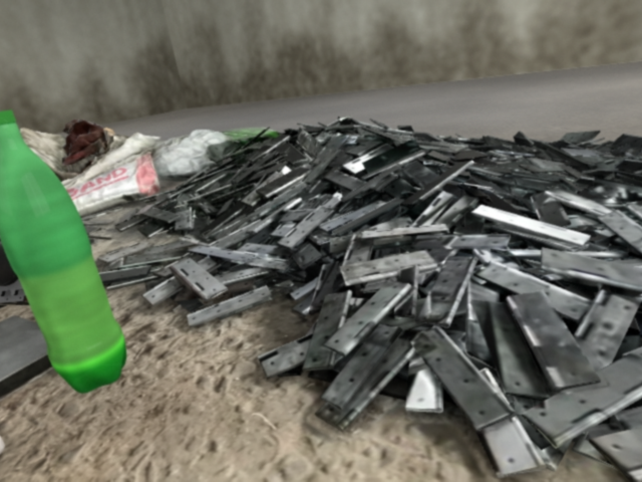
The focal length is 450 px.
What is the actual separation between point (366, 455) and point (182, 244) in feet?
2.25

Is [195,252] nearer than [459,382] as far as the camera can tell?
No

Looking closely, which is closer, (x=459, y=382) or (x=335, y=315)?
(x=459, y=382)

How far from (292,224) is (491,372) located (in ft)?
1.54

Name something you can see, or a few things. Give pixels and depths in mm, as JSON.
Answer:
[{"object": "grey metal strip", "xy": [434, 305], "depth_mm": 502}, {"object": "green bottle", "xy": [34, 229], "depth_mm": 448}, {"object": "white stuffed bag", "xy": [174, 164], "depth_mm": 1380}]

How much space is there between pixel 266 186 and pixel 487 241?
0.52m

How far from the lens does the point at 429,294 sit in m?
0.52

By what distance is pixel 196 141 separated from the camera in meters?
1.36

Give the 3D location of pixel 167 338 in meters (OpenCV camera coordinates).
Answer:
(-0.208, 0.132, 0.614)

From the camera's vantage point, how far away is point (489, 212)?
0.68 meters

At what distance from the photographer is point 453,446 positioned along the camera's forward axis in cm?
38.0

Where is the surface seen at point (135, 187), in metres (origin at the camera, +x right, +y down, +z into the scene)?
(-0.549, -0.159, 1.349)

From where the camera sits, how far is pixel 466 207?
27.48 inches

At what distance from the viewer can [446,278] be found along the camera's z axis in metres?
0.54

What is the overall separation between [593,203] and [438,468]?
1.937 ft

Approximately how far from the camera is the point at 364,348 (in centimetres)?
47.8

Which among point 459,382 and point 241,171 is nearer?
point 459,382

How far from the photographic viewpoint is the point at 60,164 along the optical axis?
55.91 inches
